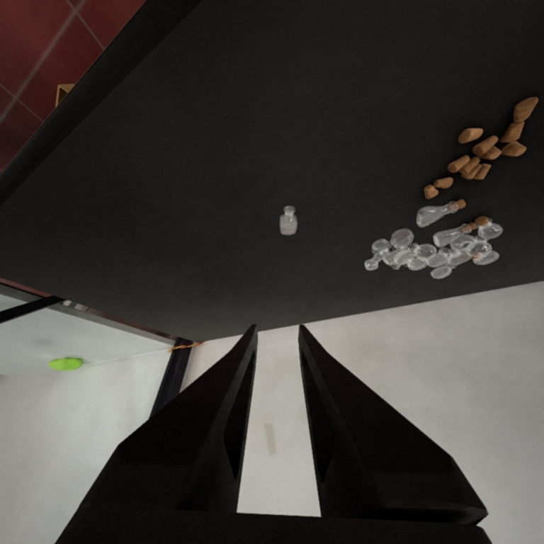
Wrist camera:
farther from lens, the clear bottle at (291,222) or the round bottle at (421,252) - The round bottle.
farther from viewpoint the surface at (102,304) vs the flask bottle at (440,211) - The surface at (102,304).
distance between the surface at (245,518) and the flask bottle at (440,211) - 8.5 inches.
